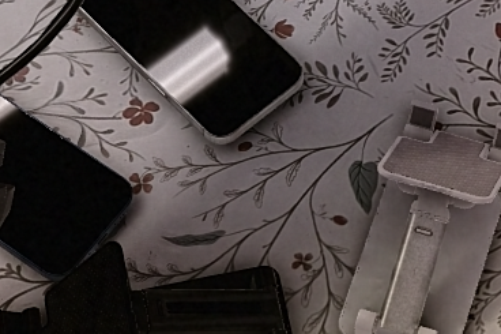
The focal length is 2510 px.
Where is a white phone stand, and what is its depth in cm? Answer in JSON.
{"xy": [400, 259], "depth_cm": 135.4}
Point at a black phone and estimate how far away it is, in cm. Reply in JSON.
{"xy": [168, 23], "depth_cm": 146.2}
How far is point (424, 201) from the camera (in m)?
1.358
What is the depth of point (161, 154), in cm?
142.9
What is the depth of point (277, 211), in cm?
141.2
